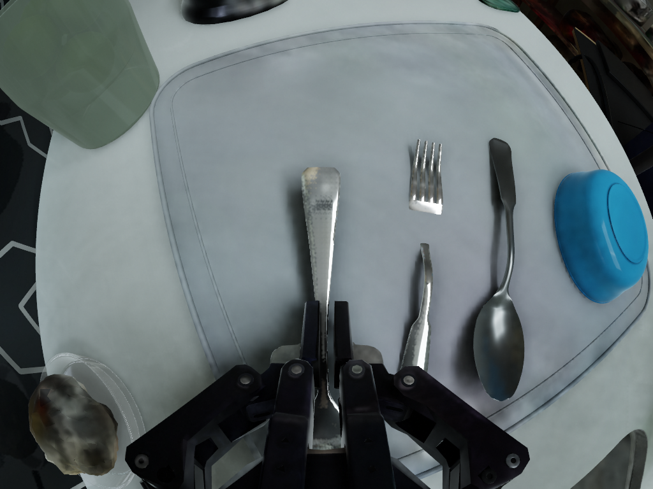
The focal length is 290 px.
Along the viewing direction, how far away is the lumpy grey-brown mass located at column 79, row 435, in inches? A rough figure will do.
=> 4 in from the camera.
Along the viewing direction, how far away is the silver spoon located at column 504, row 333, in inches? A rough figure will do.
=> 6 in from the camera.
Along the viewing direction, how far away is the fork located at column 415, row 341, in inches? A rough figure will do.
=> 6 in from the camera.
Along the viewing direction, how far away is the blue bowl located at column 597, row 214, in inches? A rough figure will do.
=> 5 in from the camera.
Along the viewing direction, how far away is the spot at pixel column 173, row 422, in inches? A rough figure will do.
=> 3 in from the camera.
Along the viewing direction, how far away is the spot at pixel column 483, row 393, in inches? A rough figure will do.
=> 6 in from the camera.
